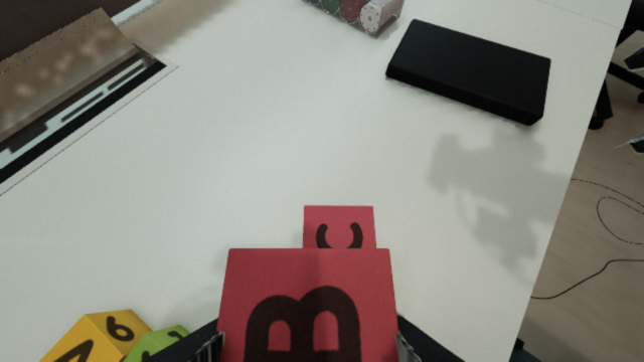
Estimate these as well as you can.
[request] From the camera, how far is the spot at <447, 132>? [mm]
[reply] 320
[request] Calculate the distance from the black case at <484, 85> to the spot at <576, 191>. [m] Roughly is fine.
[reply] 1.23
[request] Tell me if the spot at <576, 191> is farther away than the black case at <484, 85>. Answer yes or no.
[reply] yes
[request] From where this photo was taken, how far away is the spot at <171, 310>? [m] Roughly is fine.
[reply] 0.23
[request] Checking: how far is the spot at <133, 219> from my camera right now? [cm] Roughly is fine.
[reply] 27
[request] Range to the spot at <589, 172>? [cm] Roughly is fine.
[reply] 113
